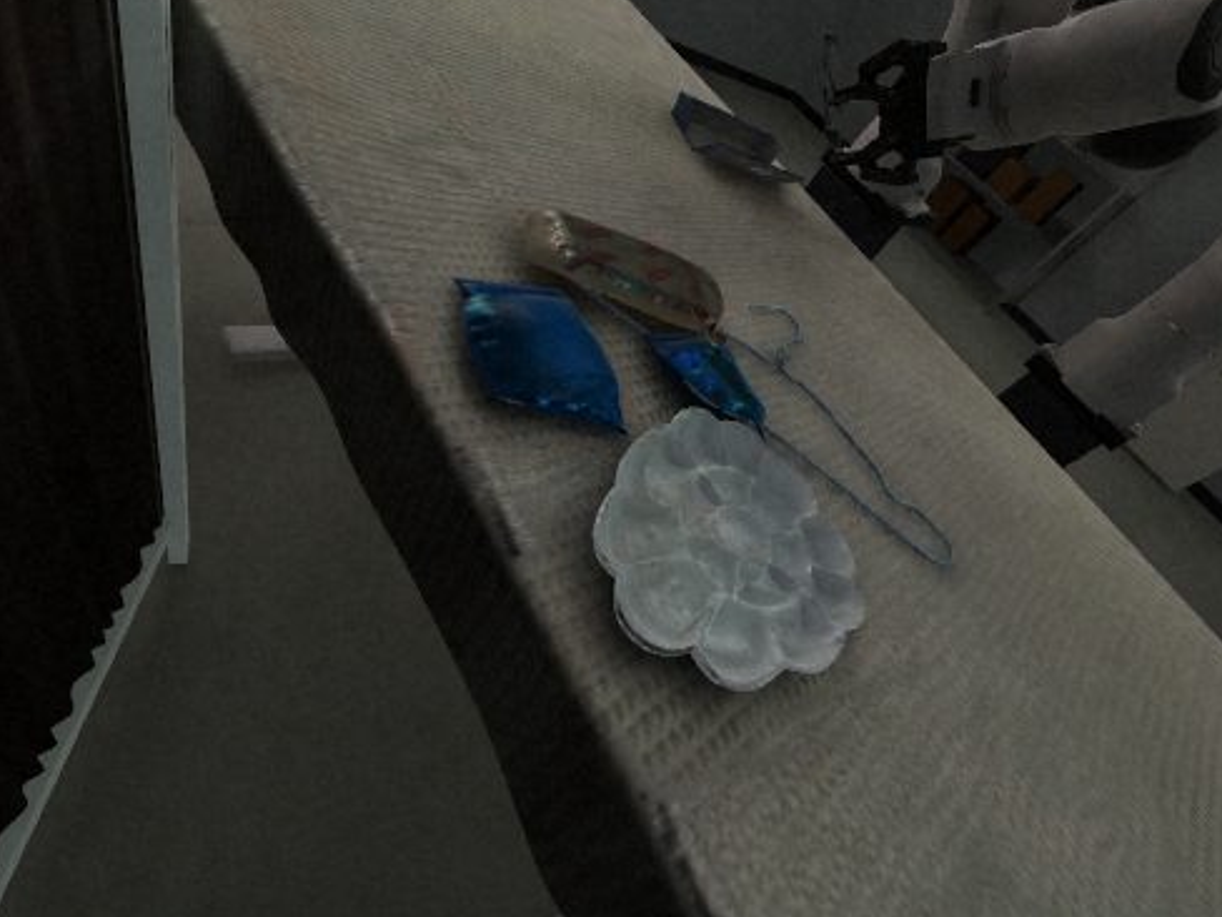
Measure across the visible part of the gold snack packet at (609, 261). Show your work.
Actual size: about 15.9 cm
Edges: (523, 221), (723, 314)
Apparent size = sqrt((723 - 523)^2 + (314 - 221)^2) = 221 px
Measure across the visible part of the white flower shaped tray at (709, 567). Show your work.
Actual size: about 14.5 cm
Edges: (640, 438), (786, 668)
Apparent size = sqrt((786 - 640)^2 + (668 - 438)^2) = 272 px
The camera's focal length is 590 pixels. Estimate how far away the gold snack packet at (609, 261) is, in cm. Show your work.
Depth = focal length * actual size / apparent size = 590 * 15.9 / 221 = 42.4 cm
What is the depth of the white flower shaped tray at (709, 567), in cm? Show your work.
Depth = focal length * actual size / apparent size = 590 * 14.5 / 272 = 31.5 cm
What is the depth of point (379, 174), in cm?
39.7
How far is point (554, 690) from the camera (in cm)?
26.4
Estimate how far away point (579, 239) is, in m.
0.415
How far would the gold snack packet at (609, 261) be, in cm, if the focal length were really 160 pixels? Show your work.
Depth = focal length * actual size / apparent size = 160 * 15.9 / 221 = 11.5 cm
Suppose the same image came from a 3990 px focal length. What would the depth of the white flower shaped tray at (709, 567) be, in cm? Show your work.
Depth = focal length * actual size / apparent size = 3990 * 14.5 / 272 = 212.7 cm
